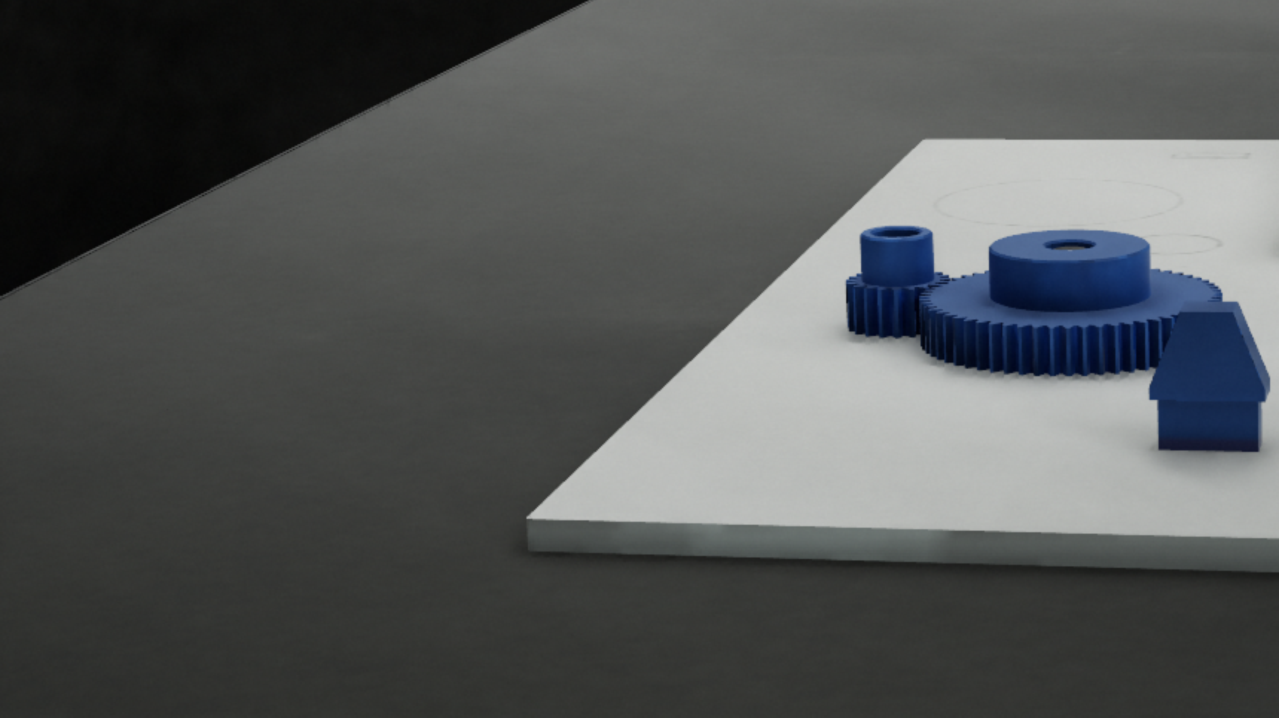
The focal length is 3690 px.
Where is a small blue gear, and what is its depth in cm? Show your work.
Location: (884, 311)
Opposite edges: (846, 282), (948, 282)
Size in pixels = 948 - 846 = 102 px
Real size ≈ 2.2 cm
Depth = focal length · real size / size in pixels = 3690 · 2.2 / 102 = 79.6 cm
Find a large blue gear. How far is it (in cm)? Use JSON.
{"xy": [1090, 306], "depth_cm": 74.9}
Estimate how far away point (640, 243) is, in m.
0.918
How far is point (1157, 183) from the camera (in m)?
0.938
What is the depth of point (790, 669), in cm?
57.8
